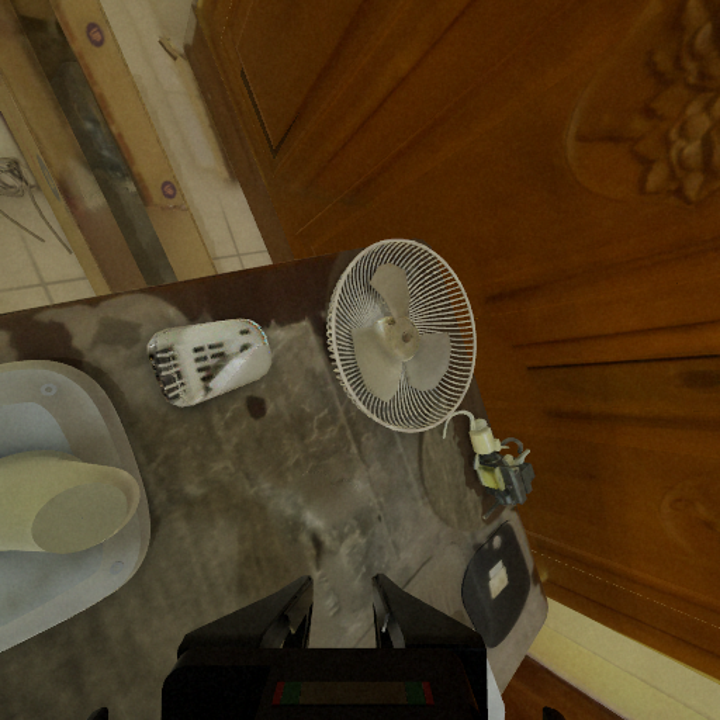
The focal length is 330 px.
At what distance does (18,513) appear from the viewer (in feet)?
0.435

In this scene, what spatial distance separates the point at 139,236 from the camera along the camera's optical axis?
730 millimetres

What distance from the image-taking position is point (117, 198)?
0.717 m

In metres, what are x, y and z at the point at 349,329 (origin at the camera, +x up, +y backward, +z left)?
(0.033, -0.358, 0.011)

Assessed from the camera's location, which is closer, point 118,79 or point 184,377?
point 184,377

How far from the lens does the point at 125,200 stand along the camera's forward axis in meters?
0.715

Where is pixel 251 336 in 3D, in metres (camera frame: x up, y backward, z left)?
(0.020, -0.283, 0.093)

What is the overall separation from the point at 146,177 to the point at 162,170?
33 mm

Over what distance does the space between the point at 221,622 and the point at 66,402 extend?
17.5 cm

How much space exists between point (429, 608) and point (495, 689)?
0.479 m

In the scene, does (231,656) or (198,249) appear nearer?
(231,656)

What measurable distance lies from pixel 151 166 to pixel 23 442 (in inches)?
23.59

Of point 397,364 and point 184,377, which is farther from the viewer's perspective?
point 397,364

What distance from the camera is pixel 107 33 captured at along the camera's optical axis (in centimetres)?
55.2

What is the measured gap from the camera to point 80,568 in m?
0.194

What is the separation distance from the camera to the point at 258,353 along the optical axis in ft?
0.936

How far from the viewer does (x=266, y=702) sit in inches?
2.69
